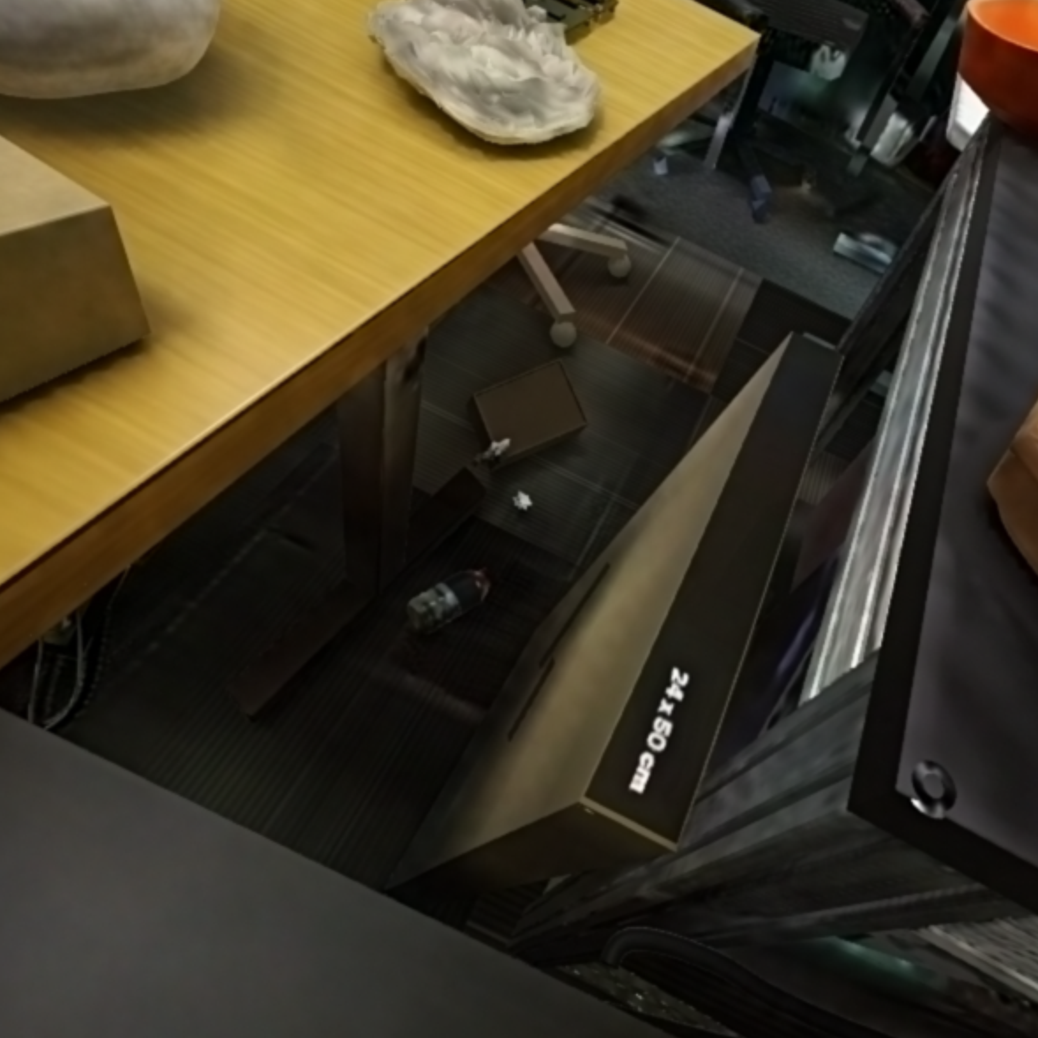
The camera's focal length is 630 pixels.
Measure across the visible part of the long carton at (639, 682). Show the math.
True span ≈ 45.7 cm
Edges: (521, 884), (834, 351)
Apparent span = √((834 − 521)² + (884 − 351)²) = 618 px
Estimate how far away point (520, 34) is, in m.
0.403
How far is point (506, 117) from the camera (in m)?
0.345
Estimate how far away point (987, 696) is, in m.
0.153
